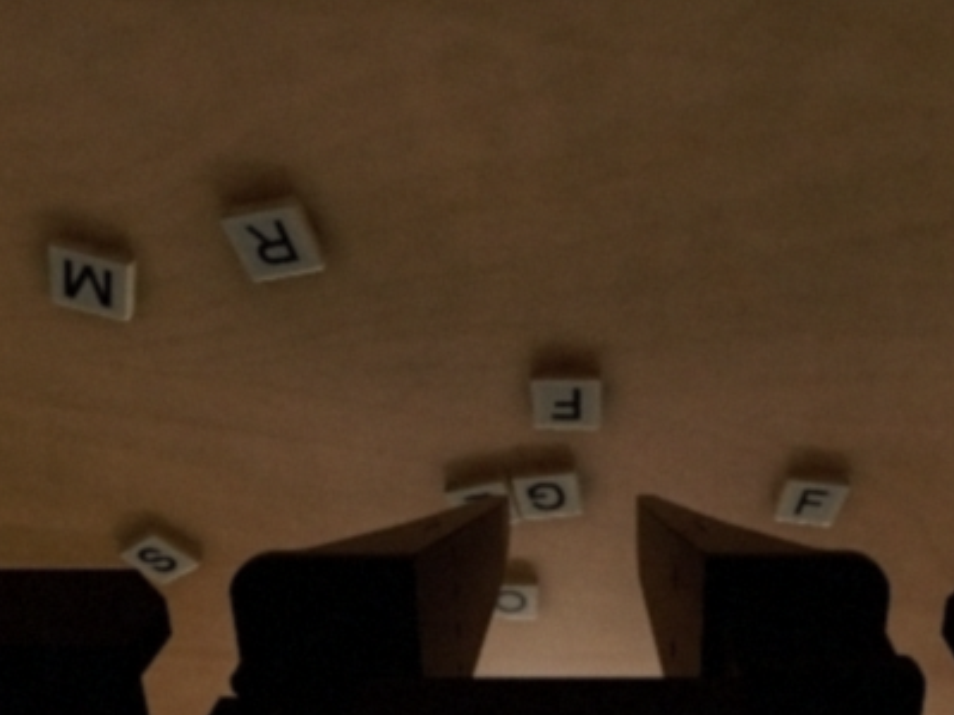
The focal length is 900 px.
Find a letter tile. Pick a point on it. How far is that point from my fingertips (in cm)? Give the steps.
Where the fingertips would meet: pixel (573, 509), depth: about 21.2 cm
Letter tile: pixel (555, 388), depth: about 23.7 cm
Forward = object depth - fingertip depth = 23.7 - 21.2 = 2.5 cm
Right of the fingertips: about -0.5 cm
Down from the fingertips: about -2.8 cm
Straight-line distance = sqrt(forward^2 + right^2 + down^2) = sqrt(2.5^2 + (-0.5)^2 + (-2.8)^2) = 3.8 cm
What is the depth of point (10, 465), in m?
0.262
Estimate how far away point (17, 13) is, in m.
0.180
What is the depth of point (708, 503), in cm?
27.1
